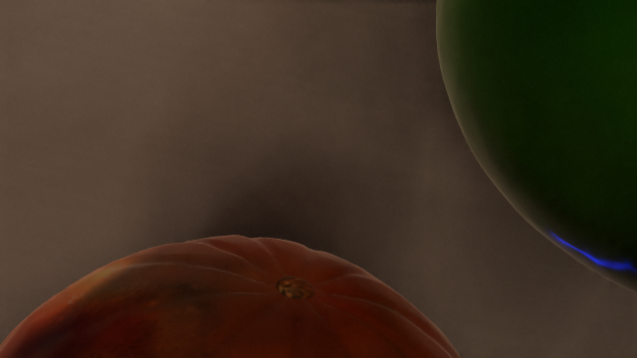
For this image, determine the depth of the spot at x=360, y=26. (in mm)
126 millimeters.
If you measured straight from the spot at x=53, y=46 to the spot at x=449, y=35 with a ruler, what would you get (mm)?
76 millimeters.
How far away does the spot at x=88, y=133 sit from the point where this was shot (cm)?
12.7 centimeters.
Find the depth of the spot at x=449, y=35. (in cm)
8.3 centimeters.
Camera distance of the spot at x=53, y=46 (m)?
0.123 meters.
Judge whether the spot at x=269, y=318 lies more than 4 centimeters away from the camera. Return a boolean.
True
